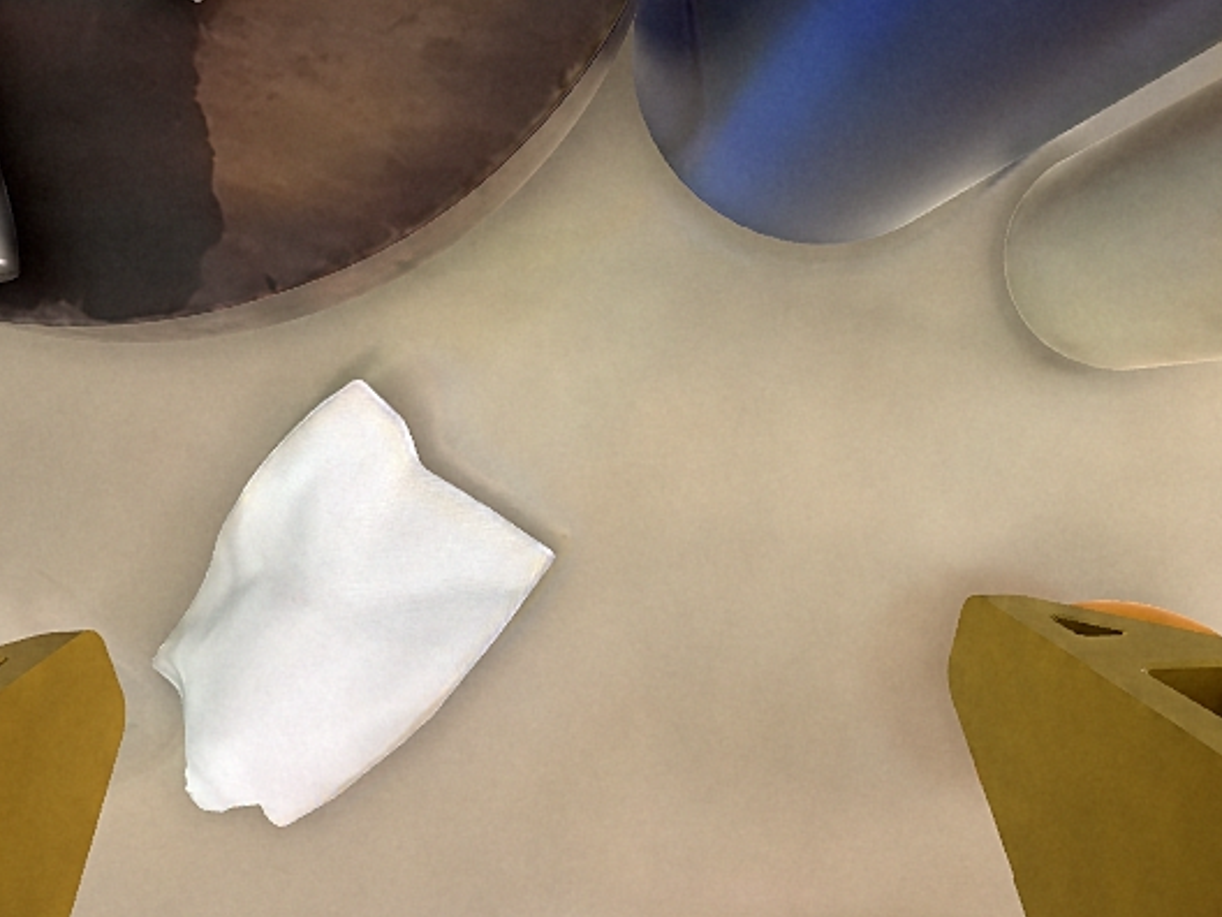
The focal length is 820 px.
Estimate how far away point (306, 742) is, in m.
0.22
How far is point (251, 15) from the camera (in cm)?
21.1
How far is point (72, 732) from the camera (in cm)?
8.4
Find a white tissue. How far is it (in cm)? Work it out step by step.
Location: (396, 582)
Opposite edges: (217, 536), (423, 722)
Apparent size = √((423 − 217)² + (722 − 536)²) = 278 px
Actual size ≈ 7.8 cm
Depth = focal length × actual size ÷ apparent size = 820 × 7.8 ÷ 278 = 23.0 cm
